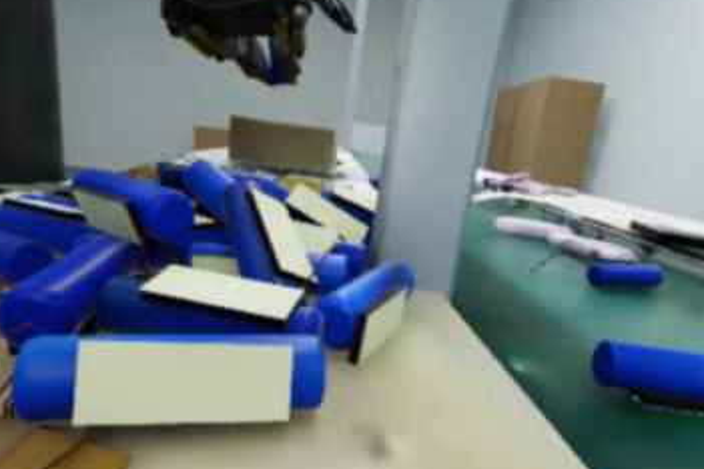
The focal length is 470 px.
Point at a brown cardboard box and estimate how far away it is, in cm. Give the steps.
Pixel: (275, 145)
Edges: (228, 137), (336, 153)
Apparent size = √((336 - 228)² + (153 - 137)²) = 109 px
True size ≈ 16.1 cm
Depth = focal length × true size / apparent size = 470 × 16.1 / 109 = 69.4 cm
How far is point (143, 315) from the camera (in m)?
0.140
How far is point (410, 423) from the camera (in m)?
0.126
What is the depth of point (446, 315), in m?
0.211
